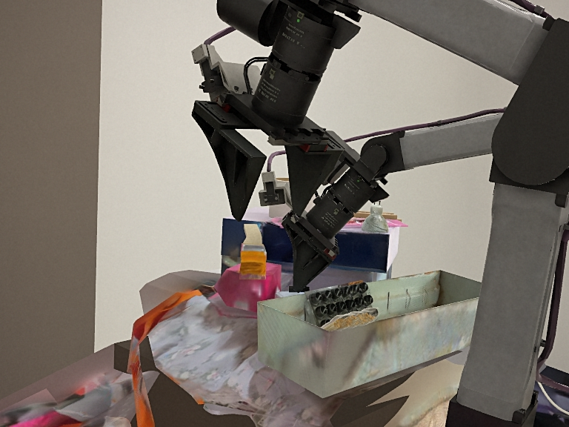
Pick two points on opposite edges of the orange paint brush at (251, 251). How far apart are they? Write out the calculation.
True span ≈ 4.2 cm
Edges: (240, 251), (266, 252)
Apparent span = sqrt((266 - 240)^2 + (252 - 251)^2) = 26 px
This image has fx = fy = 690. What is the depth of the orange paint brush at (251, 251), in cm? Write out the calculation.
Distance from the camera = focal length * true span / apparent span = 690 * 4.2 / 26 = 111.5 cm
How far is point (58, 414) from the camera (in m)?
1.154
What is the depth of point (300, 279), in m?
1.114
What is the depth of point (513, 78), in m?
0.557
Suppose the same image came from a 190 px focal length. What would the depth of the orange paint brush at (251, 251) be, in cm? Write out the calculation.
Distance from the camera = focal length * true span / apparent span = 190 * 4.2 / 26 = 30.7 cm
